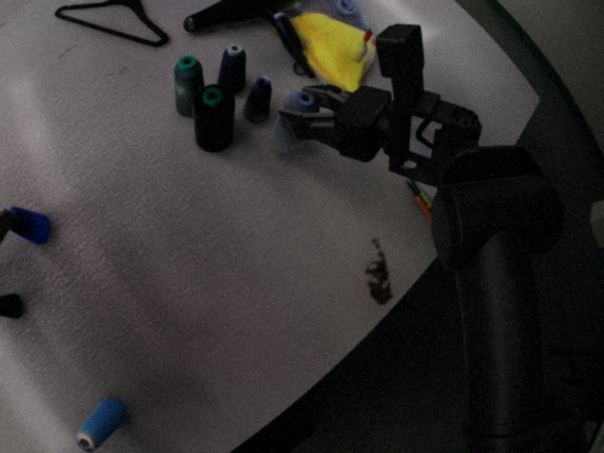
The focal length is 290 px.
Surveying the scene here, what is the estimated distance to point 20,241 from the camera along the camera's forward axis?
0.321 meters

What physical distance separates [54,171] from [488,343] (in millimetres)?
622

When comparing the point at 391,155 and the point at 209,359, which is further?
the point at 209,359

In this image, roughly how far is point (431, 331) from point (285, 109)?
1355 mm

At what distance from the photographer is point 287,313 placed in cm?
42.1

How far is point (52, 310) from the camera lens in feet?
1.048

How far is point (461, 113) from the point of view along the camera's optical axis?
0.782ft

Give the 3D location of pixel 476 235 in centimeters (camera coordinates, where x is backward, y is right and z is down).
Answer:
(-20.0, 13.6, 0.7)

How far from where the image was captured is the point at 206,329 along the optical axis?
385 millimetres

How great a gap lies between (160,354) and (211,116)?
1.114ft

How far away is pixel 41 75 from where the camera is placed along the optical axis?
37.6 cm

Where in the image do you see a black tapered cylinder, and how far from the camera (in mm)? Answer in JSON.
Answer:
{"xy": [209, 131], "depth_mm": 381}

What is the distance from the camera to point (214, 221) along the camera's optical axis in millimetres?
422

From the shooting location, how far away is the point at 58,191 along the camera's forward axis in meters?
0.358

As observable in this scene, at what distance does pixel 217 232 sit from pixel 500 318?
14.68 inches

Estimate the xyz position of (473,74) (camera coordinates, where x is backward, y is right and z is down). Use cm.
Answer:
(-71.6, 53.9, -48.0)

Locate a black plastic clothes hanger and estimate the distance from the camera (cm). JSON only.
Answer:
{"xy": [164, 38], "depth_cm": 45.6}

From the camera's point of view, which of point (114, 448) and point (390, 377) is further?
point (390, 377)
